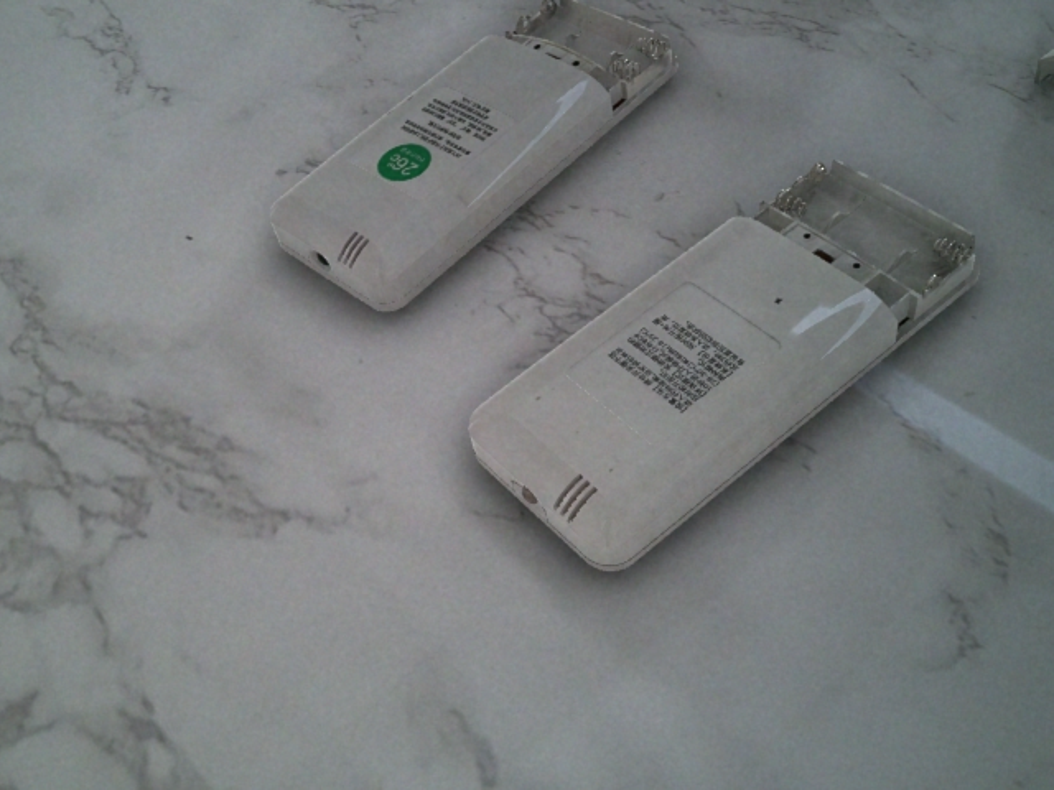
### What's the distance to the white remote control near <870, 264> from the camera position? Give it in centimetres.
31.4 centimeters.

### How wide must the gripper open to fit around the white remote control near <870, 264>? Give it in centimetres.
5.4 centimeters.

